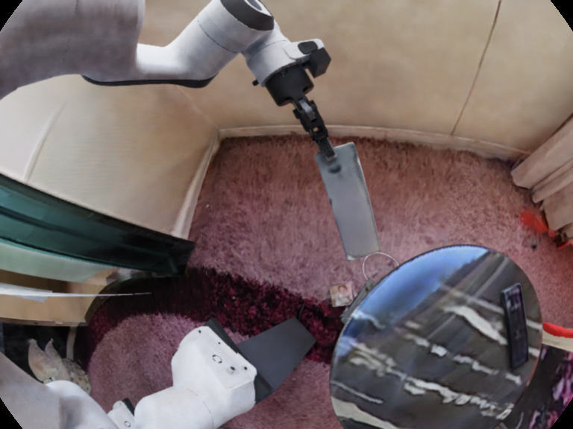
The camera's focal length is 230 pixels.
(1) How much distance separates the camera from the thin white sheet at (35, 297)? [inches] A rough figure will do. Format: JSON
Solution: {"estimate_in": 30}
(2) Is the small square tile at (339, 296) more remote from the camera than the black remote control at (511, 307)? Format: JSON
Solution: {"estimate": true}
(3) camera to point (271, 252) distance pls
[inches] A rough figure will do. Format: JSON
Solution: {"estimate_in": 41}
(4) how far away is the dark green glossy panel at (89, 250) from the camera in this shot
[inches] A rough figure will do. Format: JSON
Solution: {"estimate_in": 25}
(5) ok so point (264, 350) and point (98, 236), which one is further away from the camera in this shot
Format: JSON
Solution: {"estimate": "point (98, 236)"}
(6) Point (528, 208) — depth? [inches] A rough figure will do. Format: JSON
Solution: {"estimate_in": 27}
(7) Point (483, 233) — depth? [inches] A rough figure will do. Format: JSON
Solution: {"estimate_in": 29}
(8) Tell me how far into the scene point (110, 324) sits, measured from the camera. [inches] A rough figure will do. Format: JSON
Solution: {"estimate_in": 50}
